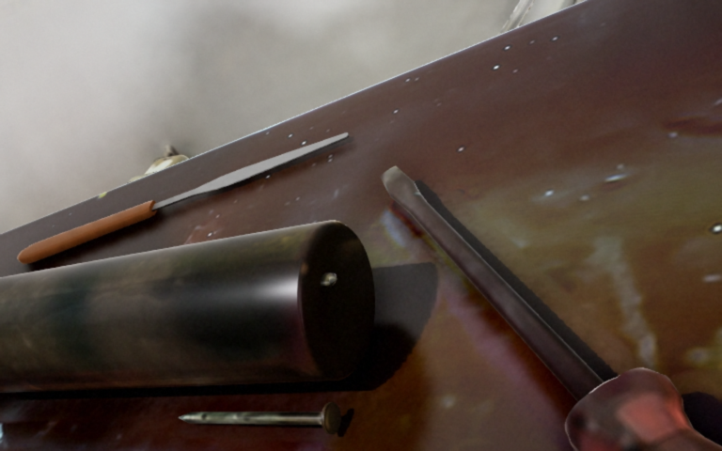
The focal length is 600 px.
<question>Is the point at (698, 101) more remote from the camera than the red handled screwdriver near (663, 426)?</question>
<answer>Yep.</answer>
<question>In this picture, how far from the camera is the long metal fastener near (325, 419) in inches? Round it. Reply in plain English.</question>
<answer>From the lens, the long metal fastener near (325, 419) is about 4 inches away.</answer>
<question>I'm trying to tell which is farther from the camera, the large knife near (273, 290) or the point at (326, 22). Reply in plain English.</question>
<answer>As for the large knife near (273, 290) and the point at (326, 22), the farther away is the point at (326, 22).</answer>
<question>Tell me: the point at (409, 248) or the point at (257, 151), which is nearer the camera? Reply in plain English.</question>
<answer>From the camera's viewpoint, the closer of the point at (409, 248) and the point at (257, 151) is the point at (409, 248).</answer>
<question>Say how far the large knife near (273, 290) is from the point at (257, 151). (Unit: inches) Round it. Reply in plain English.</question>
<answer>The direct distance between the large knife near (273, 290) and the point at (257, 151) works out to 5 inches.</answer>
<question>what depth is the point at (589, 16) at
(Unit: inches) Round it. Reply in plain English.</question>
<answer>From where the picture was taken, the point at (589, 16) is about 8 inches away.</answer>
